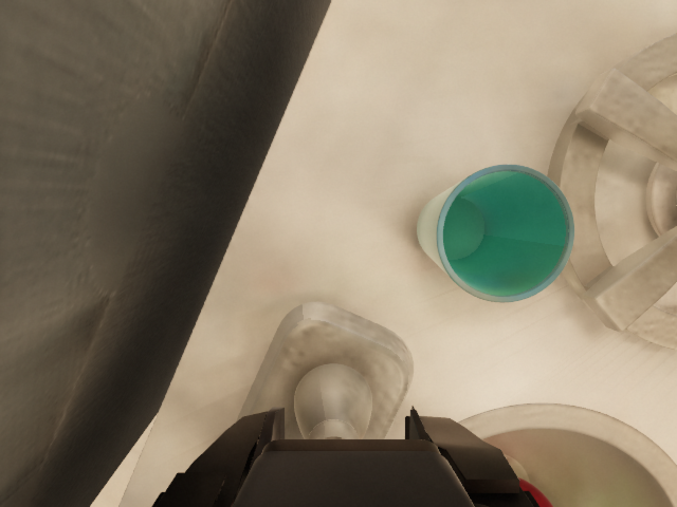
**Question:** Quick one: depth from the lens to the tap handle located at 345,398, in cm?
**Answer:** 13.9 cm

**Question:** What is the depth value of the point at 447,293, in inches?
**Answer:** 6.9 in

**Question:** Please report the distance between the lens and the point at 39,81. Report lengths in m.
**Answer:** 0.114 m

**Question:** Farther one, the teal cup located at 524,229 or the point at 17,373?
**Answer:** the point at 17,373

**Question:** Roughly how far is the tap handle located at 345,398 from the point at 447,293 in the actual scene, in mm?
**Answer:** 66 mm

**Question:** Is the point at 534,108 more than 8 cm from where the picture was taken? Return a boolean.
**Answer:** true

